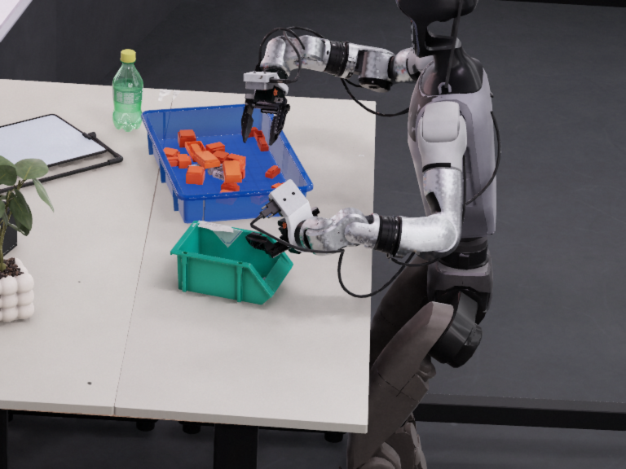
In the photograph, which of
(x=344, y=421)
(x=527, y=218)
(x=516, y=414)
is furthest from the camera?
(x=527, y=218)

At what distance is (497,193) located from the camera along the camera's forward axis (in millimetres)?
6314

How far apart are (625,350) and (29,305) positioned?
1962mm

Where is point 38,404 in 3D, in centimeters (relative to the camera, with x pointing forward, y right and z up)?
(386.1, -43.0, -26.6)

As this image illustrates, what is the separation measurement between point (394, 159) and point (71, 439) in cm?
158.5

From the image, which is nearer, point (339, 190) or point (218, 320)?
point (218, 320)

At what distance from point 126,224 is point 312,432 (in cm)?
102.1

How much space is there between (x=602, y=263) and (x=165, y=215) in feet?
6.043

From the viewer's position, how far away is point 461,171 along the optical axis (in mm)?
4142

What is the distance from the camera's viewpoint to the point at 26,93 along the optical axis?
487.9cm

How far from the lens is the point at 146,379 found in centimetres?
393.4

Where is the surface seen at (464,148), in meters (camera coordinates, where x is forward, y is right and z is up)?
(4.154, 0.255, 0.145)

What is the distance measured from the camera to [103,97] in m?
4.878

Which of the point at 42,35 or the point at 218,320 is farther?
the point at 42,35

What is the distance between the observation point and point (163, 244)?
4342 mm

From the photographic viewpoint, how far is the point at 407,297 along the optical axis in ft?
14.961

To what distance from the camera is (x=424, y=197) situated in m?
4.311
